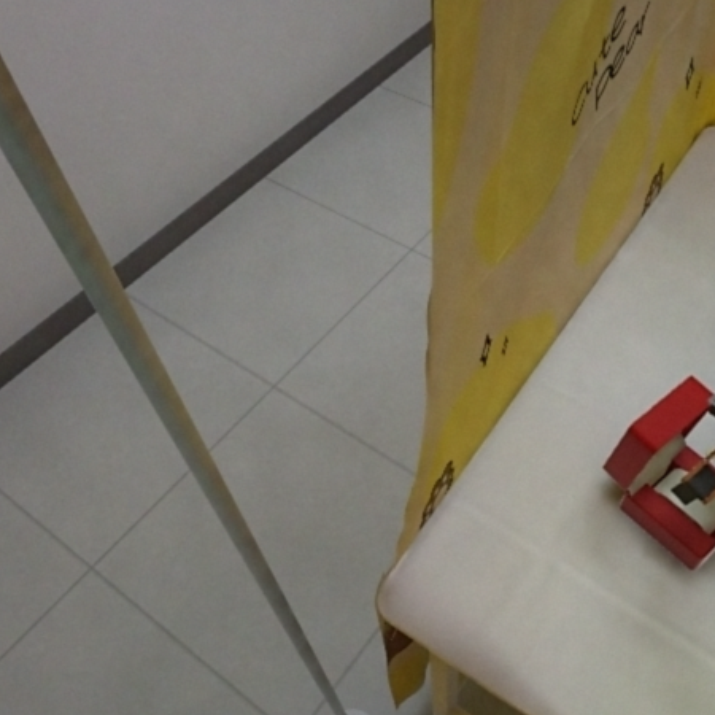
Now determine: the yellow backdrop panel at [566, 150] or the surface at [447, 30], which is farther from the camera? yellow backdrop panel at [566, 150]
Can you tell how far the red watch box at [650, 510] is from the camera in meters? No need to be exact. 0.8
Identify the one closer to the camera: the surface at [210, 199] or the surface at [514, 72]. surface at [514, 72]
